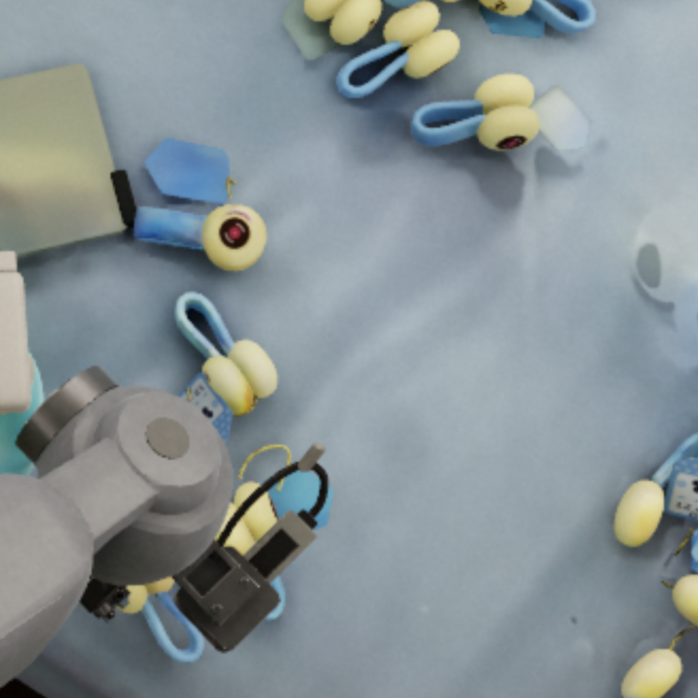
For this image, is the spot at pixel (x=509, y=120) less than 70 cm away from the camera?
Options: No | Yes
No
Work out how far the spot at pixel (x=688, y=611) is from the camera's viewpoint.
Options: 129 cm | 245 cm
129 cm
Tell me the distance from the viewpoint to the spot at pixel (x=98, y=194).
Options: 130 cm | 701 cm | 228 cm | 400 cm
130 cm
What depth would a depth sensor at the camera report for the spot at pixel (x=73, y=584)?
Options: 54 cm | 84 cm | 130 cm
84 cm
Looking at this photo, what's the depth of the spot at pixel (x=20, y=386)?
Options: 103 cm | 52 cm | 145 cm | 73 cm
103 cm
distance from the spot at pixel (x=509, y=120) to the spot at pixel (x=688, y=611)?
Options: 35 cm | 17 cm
35 cm
